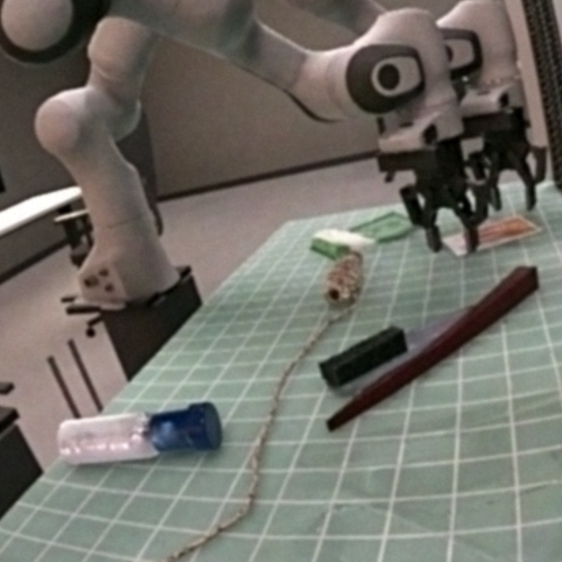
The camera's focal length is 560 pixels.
<question>The spot at [540, 233] or the long dark red bar seen at [523, 275], which one's closer?</question>
<answer>the long dark red bar seen at [523, 275]</answer>
<question>the spot at [512, 114] or the spot at [225, 392] nearer to camera</question>
<answer>the spot at [225, 392]</answer>
<question>Is the spot at [400, 388] nearer the camera than the spot at [385, 42] is?</question>
<answer>yes</answer>
<question>Is the spot at [535, 215] in excess of 20 in from the lens?</question>
<answer>yes</answer>
<question>I'd like the distance from the camera to the spot at [505, 98]. In inches, please.</question>
<answer>about 29.4 in</answer>
<question>How far does the long dark red bar seen at [523, 275] sit from the spot at [540, 233], in inches?</question>
<answer>about 8.3 in</answer>
<question>How much is the distance from the spot at [385, 42] to the spot at [505, 98], in inches?</question>
<answer>about 9.5 in</answer>
